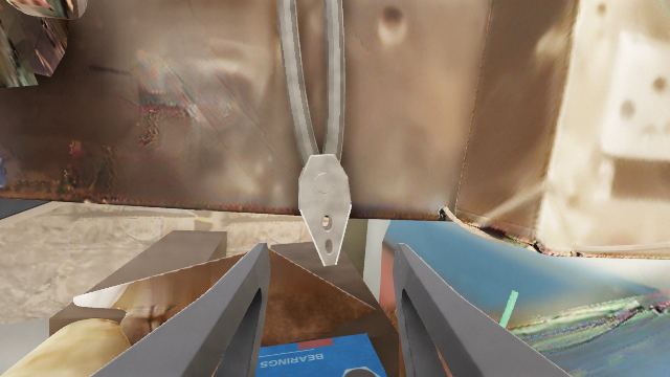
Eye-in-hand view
The mint-green strip located at (509, 304) sits deeper in the scene than the point at (661, 223), by 0.029 m.
The point at (143, 265) sits deeper in the scene than the point at (622, 214), by 0.493 m.
The point at (68, 310) sits deeper in the scene than the grey steel pliers located at (322, 190), by 0.284 m.
